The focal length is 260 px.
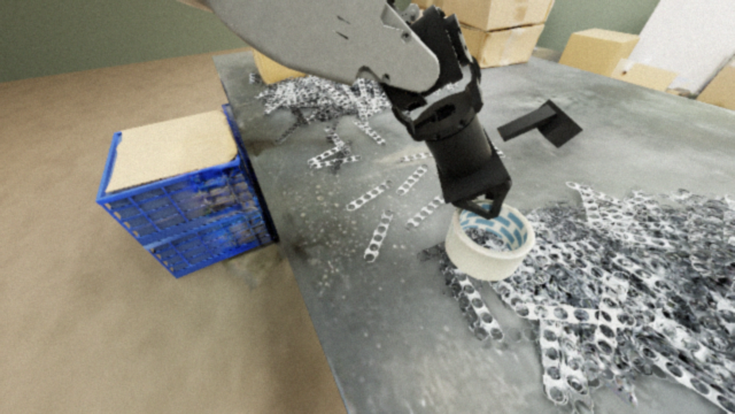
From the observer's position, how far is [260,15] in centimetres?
18.3

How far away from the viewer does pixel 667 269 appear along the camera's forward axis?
0.333m

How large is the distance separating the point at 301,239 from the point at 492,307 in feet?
0.970

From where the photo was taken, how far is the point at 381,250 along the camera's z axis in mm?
404

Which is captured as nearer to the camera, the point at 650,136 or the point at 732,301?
the point at 732,301

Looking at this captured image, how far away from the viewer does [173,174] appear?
43.00 inches

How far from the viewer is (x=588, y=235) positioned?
390mm

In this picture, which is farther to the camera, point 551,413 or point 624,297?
point 624,297

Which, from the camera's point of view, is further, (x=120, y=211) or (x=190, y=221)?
(x=190, y=221)

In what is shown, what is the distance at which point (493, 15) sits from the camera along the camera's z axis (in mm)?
872

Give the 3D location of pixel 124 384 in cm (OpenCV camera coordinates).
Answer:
(-100.5, 73.4, 106.0)

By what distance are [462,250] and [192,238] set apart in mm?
1427

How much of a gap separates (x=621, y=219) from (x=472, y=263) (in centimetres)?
31.8

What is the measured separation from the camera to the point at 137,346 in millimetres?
1162

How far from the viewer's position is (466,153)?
0.841 ft

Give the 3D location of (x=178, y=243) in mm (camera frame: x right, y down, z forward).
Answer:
(-952, 182, 1290)

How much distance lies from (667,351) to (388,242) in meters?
0.350
